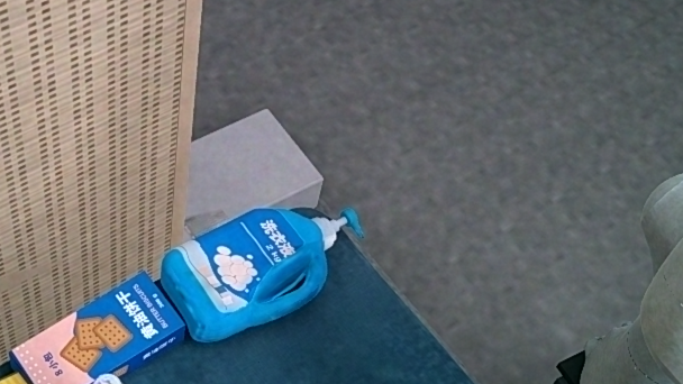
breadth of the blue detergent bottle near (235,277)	0.15 meters.
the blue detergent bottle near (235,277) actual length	0.22 meters.
